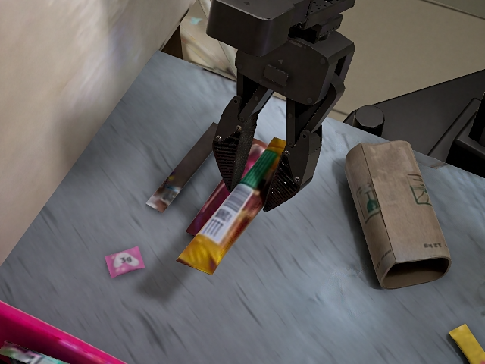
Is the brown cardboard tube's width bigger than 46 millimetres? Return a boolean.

True

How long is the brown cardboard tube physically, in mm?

Approximately 148 millimetres.

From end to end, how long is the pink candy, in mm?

Approximately 35 millimetres.

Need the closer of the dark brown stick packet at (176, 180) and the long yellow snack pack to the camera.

The long yellow snack pack.

